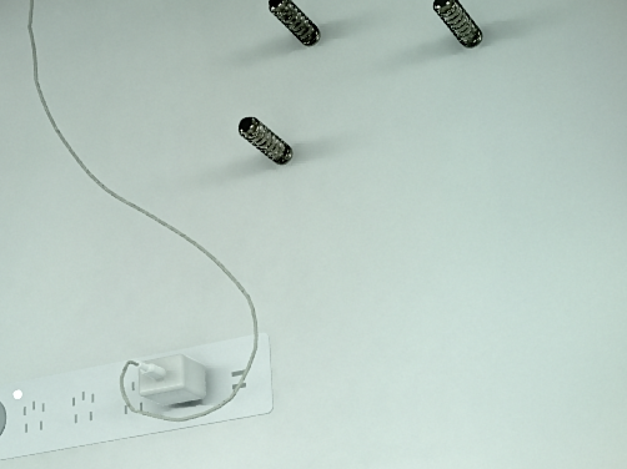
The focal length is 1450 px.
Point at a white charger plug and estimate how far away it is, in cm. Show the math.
Position in the image: (171, 378)
Endpoints: (138, 385), (204, 374)
Size in the image = √((204 − 138)² + (385 − 374)²) = 67 px
Actual size ≈ 4.6 cm
Distance from the camera = focal length × actual size / size in the image = 1450 × 4.6 / 67 = 99.6 cm
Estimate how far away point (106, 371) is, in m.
1.037
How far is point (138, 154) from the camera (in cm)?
108.6
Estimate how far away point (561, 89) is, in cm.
93.7
